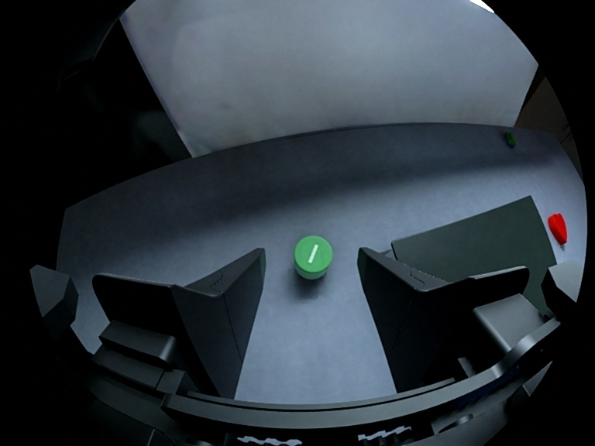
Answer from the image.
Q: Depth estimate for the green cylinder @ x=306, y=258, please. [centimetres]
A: 15.5 centimeters from the camera.
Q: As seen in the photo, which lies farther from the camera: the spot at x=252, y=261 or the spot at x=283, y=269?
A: That would be the spot at x=283, y=269.
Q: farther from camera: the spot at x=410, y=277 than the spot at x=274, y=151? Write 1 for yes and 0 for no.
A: 0
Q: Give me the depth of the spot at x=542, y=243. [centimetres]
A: That's 14.5 centimeters.
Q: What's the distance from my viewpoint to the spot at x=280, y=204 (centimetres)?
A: Looks like 20.5 centimeters.
